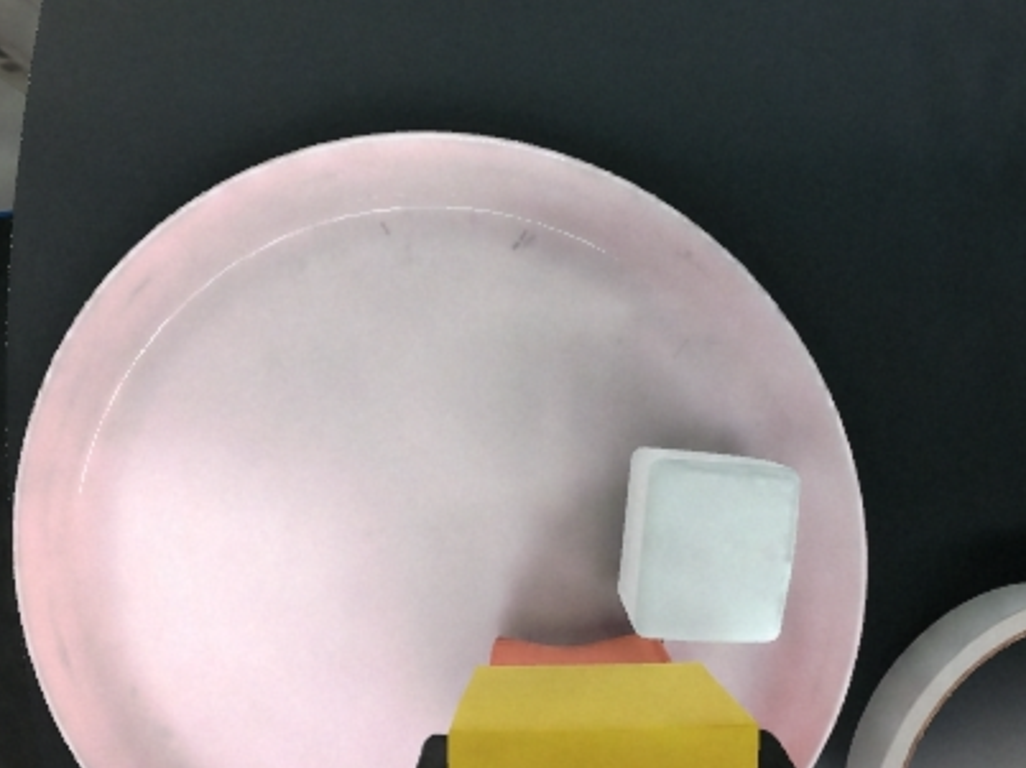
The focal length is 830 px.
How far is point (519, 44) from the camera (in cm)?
18.5
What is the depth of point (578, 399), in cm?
17.6
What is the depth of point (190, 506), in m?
0.173
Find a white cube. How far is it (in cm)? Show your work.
Pixel: (682, 524)
Endpoints: (699, 640), (718, 454)
Size in pixels = √((718 − 699)² + (640 − 454)²) = 187 px
Real size ≈ 3.4 cm
Distance from the camera = focal length × real size / size in pixels = 830 × 3.4 / 187 = 15.1 cm
